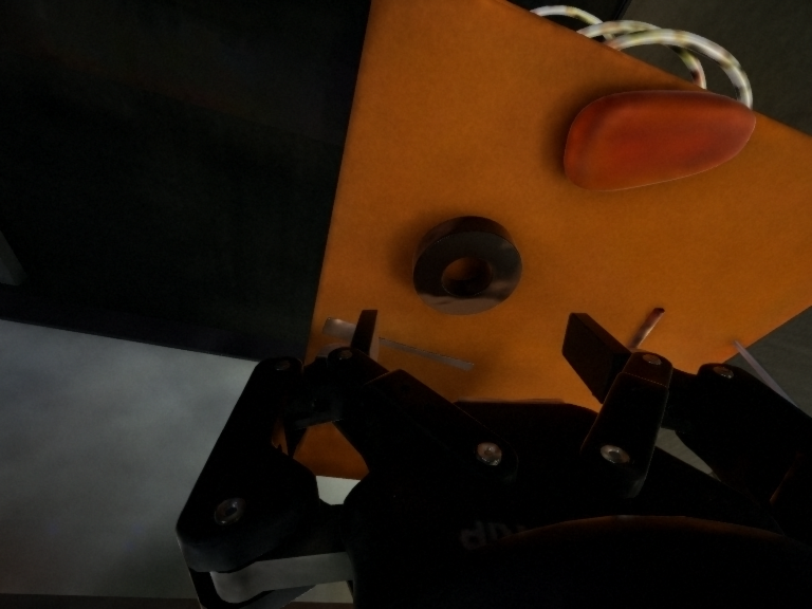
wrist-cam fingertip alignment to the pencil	right: 17.5 cm, down: 6.7 cm
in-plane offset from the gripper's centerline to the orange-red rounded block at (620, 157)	right: 8.1 cm, up: 7.2 cm
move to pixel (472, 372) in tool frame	right: 3.5 cm, down: 12.7 cm, forward: 13.9 cm
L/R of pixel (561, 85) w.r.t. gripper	right
